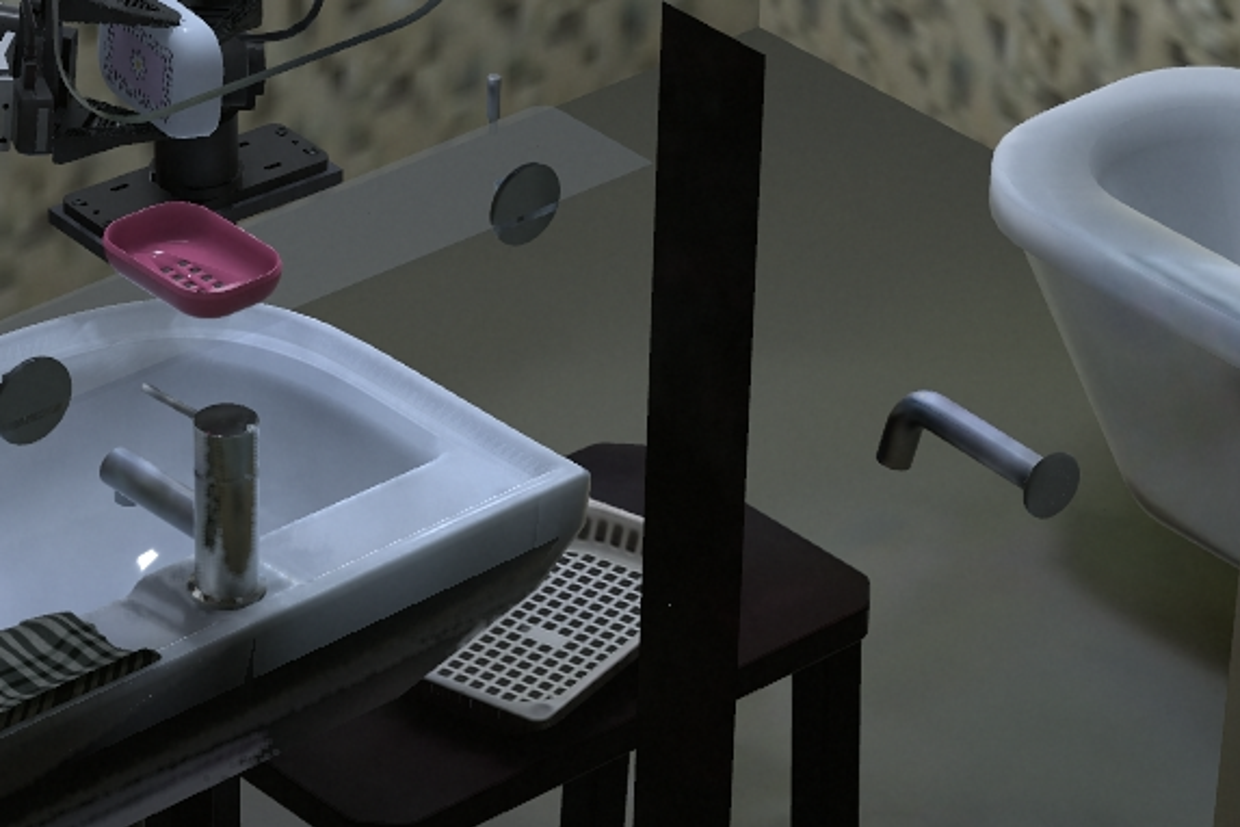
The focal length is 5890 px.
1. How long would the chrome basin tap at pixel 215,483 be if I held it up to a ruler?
0.14 m.
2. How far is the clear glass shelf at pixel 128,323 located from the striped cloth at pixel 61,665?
0.24 m.
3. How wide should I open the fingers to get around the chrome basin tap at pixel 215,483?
0.04 m.
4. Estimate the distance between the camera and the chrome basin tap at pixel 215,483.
3.83 m.
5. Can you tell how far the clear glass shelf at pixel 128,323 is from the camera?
3.72 m.
